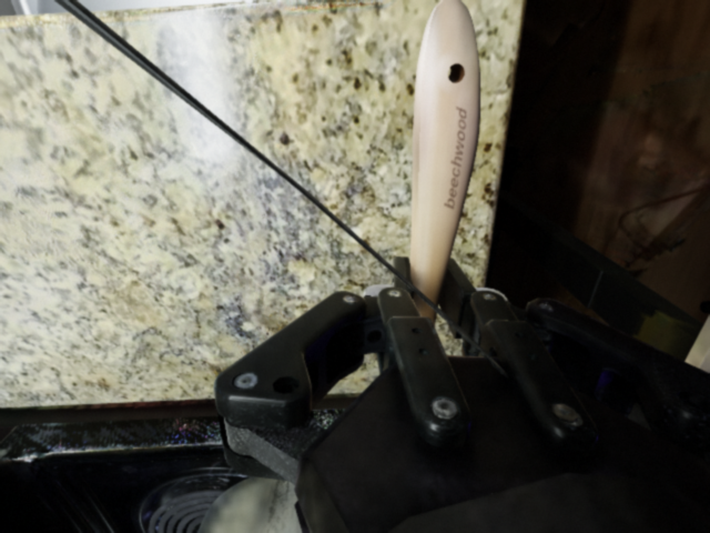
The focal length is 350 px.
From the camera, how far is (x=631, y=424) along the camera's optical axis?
0.255ft

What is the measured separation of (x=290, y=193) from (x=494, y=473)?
11.12 inches

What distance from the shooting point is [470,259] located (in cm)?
34.7

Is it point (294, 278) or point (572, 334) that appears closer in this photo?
point (572, 334)

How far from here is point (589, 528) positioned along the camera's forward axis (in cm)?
3.4

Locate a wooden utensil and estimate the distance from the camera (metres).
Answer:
(444, 100), 0.119 metres

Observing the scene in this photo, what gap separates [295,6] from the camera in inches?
9.90

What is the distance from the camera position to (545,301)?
12.3 centimetres

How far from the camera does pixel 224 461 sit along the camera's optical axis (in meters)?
0.398

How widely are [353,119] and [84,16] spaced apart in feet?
0.787

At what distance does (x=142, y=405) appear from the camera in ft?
1.436

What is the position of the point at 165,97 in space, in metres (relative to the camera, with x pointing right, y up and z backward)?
(-0.151, 0.135, -0.277)

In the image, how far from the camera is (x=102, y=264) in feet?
1.127

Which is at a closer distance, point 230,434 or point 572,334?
point 230,434

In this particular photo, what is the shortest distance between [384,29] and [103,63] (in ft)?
0.706

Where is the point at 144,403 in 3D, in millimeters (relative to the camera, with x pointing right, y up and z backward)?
(-267, -174, -441)

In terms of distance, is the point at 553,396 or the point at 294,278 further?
the point at 294,278

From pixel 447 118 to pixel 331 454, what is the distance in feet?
0.357
